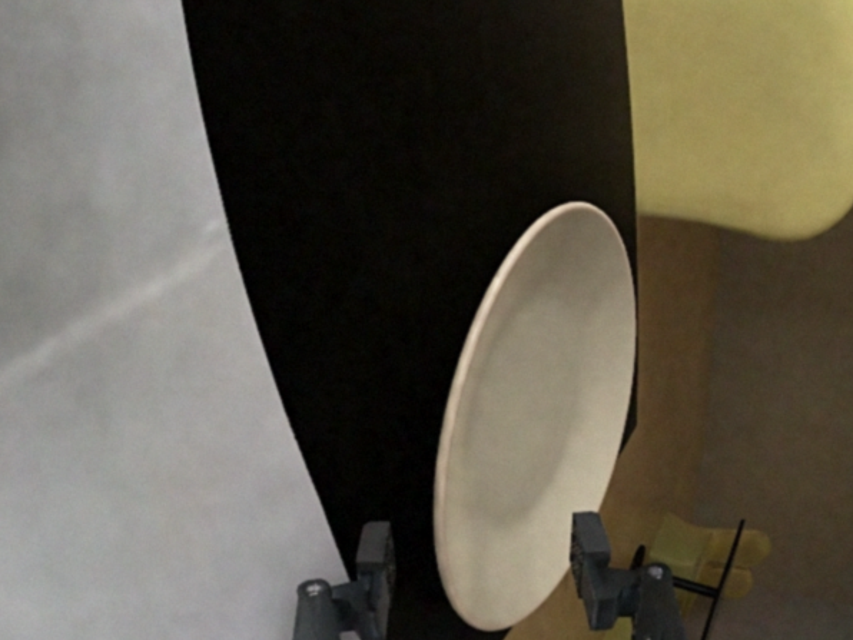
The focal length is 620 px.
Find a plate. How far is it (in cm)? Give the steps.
Location: (548, 298)
Opposite edges: (482, 629), (588, 203)
Size in pixels = sqrt((588 - 482)^2 + (629 - 203)^2) = 439 px
Actual size ≈ 16.9 cm
Depth = focal length * actual size / size in pixels = 620 * 16.9 / 439 = 23.9 cm
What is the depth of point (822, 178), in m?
0.781
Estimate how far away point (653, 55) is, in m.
0.789
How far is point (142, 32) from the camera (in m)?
0.094
